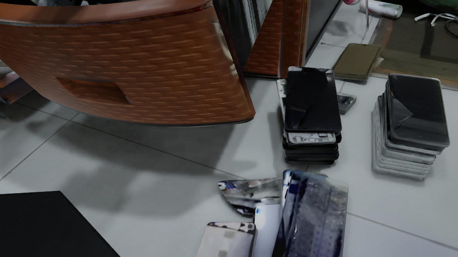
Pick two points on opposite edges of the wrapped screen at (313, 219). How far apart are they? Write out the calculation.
Physical size ≈ 8.8 cm
Endpoints: (282, 212), (345, 228)
Apparent size = √((345 - 282)² + (228 - 212)²) = 65 px
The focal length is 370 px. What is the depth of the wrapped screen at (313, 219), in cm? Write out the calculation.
Depth = focal length × physical size / apparent size = 370 × 8.8 / 65 = 50.1 cm
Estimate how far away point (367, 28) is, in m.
0.932
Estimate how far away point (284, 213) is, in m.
0.520
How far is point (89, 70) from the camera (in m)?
0.470
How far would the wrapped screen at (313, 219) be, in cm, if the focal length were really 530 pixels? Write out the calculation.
Depth = focal length × physical size / apparent size = 530 × 8.8 / 65 = 71.8 cm
